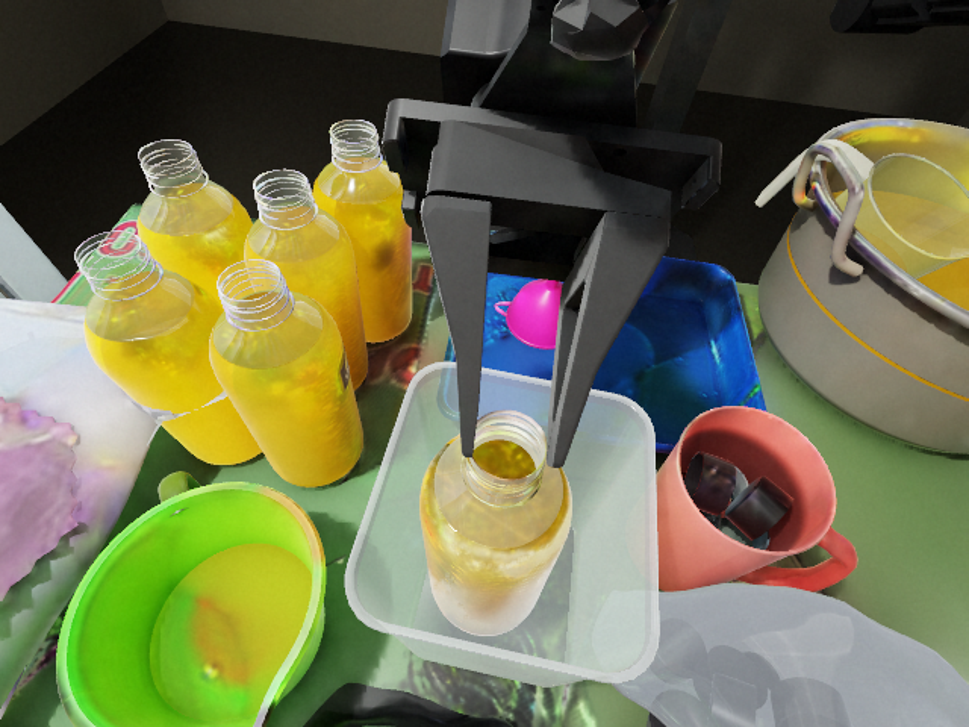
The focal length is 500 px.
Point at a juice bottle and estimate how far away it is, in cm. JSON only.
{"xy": [282, 329], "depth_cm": 22.7}
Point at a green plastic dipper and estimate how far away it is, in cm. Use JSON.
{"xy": [149, 655], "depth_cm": 25.0}
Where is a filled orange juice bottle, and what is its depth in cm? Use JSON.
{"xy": [517, 521], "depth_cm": 17.2}
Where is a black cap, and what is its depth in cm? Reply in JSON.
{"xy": [716, 492], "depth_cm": 24.9}
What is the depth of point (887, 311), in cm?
32.3
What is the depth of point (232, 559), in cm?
28.0
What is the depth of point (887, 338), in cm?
33.1
